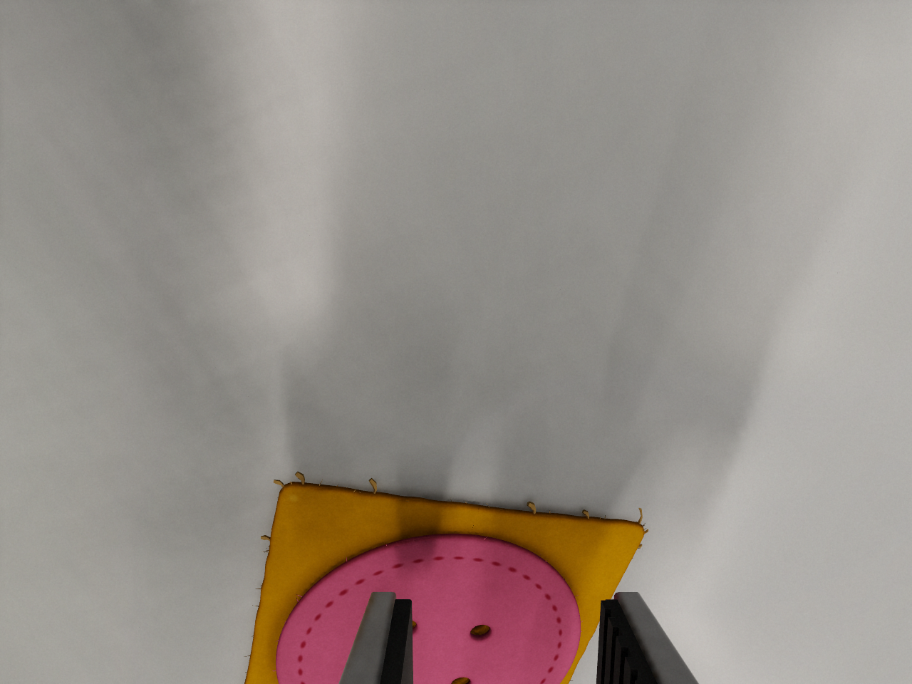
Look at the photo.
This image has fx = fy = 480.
Work out how far the gripper fingertips are from the spot at (784, 28). Give it in cm. Answer in JSON. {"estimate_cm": 12.4}
How far are the gripper fingertips from the spot at (278, 390) (cm)? Answer in JSON. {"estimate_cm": 6.6}
Looking down the gripper's axis, how far ahead of the tips is the spot at (808, 244) (cm)? Answer in JSON. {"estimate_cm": 2.8}
sideways offset the spot at (808, 244) vs gripper
Give it in cm. Answer in JSON. Use signs: + is right. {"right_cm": 6.7}
In this wrist-cam shot, should you move up or down to point straight at the spot at (808, 244)? Answer in JSON. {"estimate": "up"}
